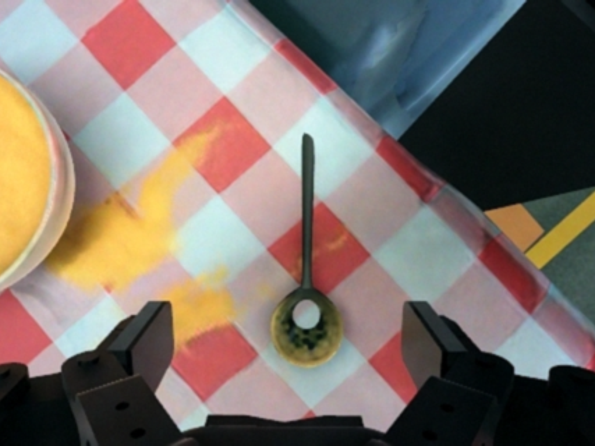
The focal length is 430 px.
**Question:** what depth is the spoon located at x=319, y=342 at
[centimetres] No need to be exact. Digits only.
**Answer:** 23

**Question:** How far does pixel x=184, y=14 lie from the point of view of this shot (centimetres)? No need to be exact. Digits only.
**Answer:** 24

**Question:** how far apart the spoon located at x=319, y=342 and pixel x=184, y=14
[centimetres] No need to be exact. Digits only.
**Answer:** 20

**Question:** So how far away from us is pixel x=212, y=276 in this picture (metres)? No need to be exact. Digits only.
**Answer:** 0.23

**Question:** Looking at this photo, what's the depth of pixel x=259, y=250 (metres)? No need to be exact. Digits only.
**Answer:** 0.23

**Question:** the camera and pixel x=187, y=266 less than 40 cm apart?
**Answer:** Yep.

